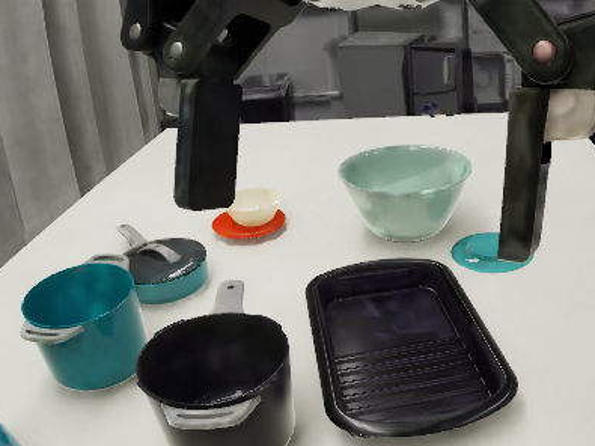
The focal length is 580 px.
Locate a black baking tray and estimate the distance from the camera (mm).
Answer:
(421, 381), 477 mm

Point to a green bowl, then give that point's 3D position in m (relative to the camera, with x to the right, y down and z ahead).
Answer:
(422, 196), at (0.140, -0.029, 0.637)

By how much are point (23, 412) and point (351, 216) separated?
19.58 inches

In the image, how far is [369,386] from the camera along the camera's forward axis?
0.481 meters

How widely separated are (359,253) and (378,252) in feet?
0.079

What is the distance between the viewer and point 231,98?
0.555 ft

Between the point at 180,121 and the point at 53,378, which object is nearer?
the point at 180,121

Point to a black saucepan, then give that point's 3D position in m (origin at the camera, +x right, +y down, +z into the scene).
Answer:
[205, 409], at (-0.062, 0.123, 0.366)

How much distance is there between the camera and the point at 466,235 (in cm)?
70.7

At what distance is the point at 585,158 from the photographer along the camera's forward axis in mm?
890

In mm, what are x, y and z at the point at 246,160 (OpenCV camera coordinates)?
(-96, -115, 1066)

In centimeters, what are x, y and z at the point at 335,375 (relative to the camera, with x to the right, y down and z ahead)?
(2.9, 12.5, 46.0)

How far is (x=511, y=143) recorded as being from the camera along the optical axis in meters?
0.113

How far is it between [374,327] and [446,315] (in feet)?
0.242

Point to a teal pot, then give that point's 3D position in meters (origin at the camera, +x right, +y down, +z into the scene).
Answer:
(76, 339), at (-0.193, 0.104, 0.474)

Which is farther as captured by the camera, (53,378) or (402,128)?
(402,128)

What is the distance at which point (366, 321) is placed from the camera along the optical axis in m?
0.568

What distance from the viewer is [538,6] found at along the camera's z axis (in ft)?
0.342

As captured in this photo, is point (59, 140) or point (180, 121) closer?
point (180, 121)

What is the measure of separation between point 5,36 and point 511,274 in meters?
0.951

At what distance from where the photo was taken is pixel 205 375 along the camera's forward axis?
484 millimetres
